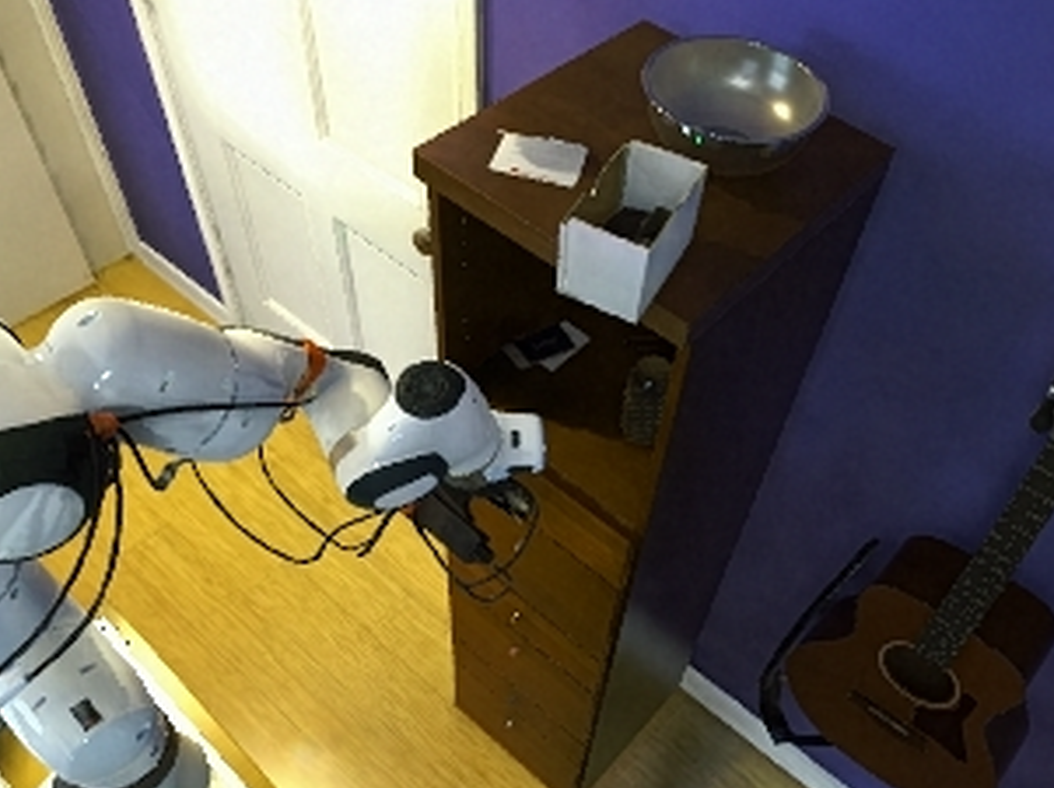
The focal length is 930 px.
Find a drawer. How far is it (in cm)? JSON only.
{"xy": [481, 709], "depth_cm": 204.9}
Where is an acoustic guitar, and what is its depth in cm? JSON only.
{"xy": [936, 733], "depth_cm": 144.9}
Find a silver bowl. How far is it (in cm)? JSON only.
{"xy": [688, 89], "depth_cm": 104.7}
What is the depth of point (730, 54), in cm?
103.6
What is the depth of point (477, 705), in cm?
205.0
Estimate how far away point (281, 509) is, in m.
2.465
